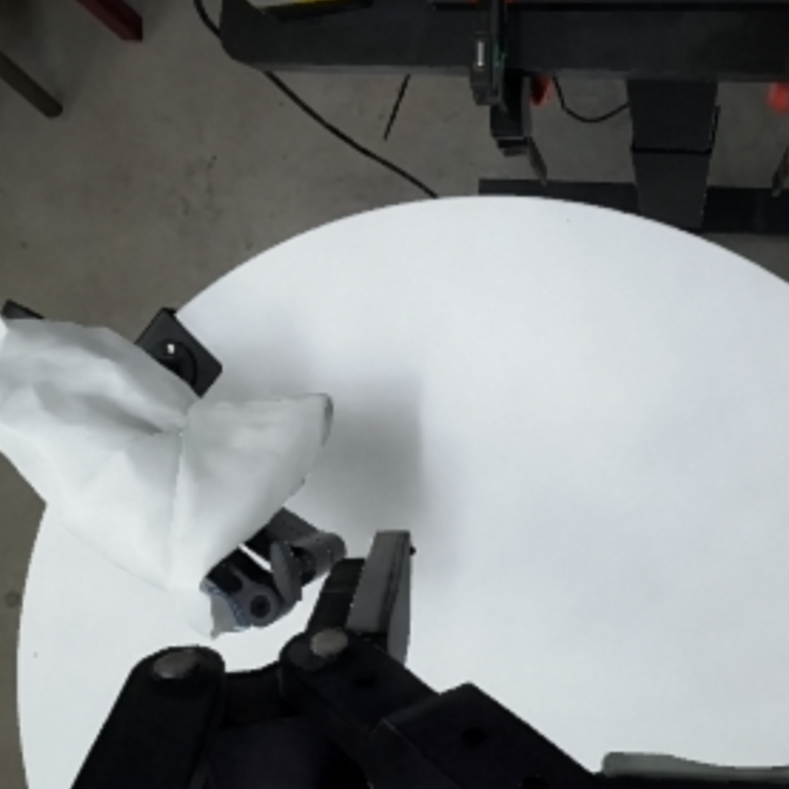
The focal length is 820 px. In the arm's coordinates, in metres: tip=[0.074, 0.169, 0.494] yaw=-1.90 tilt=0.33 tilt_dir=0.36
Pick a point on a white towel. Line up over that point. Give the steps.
White towel: pixel (103, 434)
Spot straight below the gripper: (645, 433)
Offset right in the picture: about -0.318 m
Offset up in the picture: about -0.002 m
Picture right, in the arm's axes = (cos(yaw), sin(yaw)) = (cos(-1.90), sin(-1.90)) = (-0.323, -0.946)
Picture up, in the arm's axes = (-sin(yaw), cos(yaw)) = (0.946, -0.323)
Move = offset right * picture right + offset up * picture up = -0.318 * (-0.323, -0.946) + (-0.002) * (0.946, -0.323) = (0.101, 0.301) m
Goal = tip + move = (0.074, 0.169) + (0.101, 0.301) = (0.175, 0.470) m
Length of the move = sqrt(0.101^2 + 0.301^2) = 0.317 m
Lined up before the move (within 0.02 m)? 0.317 >= 0.02, so no
